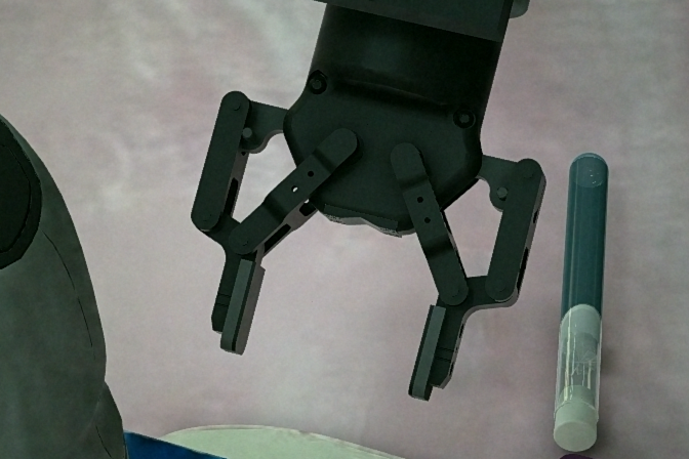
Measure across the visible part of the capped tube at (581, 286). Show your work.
True size ≈ 2.0 cm
Edges: (561, 286), (603, 288)
Apparent size = √((603 − 561)² + (288 − 286)²) = 42 px
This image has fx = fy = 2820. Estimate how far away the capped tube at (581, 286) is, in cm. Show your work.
Depth = focal length × true size ÷ apparent size = 2820 × 2.0 ÷ 42 = 134.3 cm
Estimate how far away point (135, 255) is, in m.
1.42
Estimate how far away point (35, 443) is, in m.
0.74
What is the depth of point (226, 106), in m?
1.16
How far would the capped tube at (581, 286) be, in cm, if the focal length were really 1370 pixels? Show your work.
Depth = focal length × true size ÷ apparent size = 1370 × 2.0 ÷ 42 = 65.2 cm
